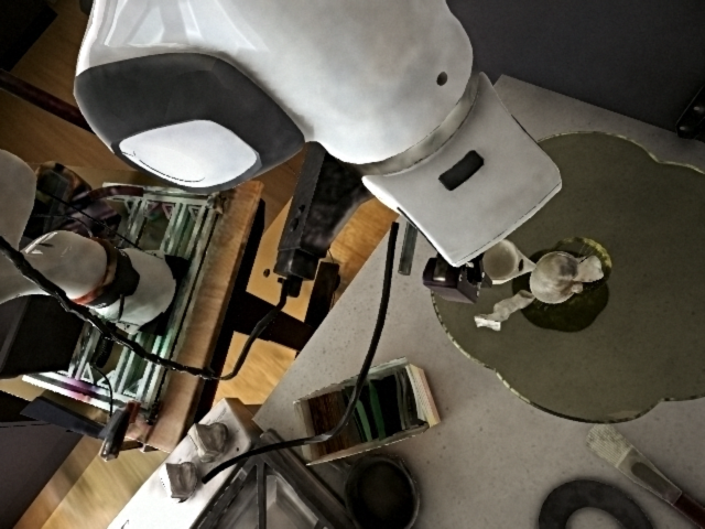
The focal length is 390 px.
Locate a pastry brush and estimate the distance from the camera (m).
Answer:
(658,484), 0.420 m

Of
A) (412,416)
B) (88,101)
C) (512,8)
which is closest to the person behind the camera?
(88,101)

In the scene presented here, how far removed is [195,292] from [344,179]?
712mm

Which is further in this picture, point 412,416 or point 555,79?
point 555,79

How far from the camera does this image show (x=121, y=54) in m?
0.153

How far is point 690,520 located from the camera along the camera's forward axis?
41.1 centimetres

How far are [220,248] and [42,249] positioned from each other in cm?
33.9

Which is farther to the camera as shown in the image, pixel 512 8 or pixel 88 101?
pixel 512 8

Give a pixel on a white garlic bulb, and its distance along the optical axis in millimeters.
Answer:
(553,277), 368 millimeters

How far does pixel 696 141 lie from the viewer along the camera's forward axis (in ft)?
1.714

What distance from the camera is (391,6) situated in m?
0.130

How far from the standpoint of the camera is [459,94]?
6.90 inches

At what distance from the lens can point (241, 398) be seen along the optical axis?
1571mm

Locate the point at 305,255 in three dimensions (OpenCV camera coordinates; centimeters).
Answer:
(-3.2, -0.6, 26.6)

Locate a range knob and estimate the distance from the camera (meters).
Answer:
(207, 438), 0.559 meters

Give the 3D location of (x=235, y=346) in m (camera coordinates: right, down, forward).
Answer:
(-0.494, 0.345, 1.652)

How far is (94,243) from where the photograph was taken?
27.36 inches

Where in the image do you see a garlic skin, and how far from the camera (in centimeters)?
(503, 314), 41.6 centimeters

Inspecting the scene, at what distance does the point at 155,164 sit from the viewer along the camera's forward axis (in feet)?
0.636

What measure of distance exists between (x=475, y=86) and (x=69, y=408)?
1042 mm

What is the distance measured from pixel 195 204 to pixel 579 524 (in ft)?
2.936
